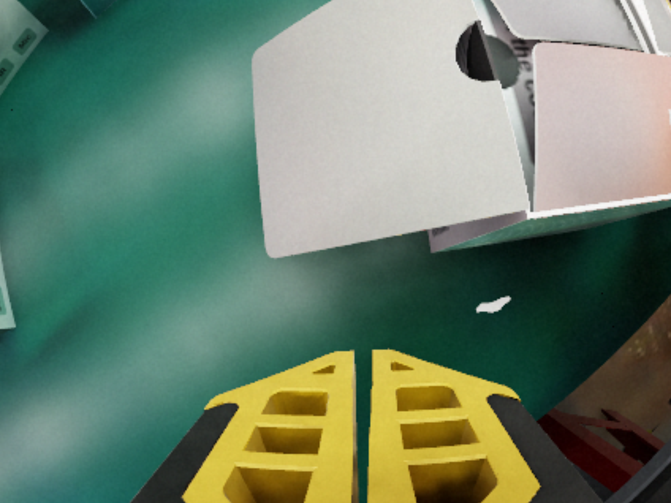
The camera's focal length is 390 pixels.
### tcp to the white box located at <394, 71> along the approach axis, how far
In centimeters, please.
~4.2 cm.

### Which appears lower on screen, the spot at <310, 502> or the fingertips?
The spot at <310, 502>.

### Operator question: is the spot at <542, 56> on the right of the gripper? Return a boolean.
True

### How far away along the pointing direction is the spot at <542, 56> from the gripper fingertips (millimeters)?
~20 mm.

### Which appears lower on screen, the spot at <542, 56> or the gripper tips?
The gripper tips.

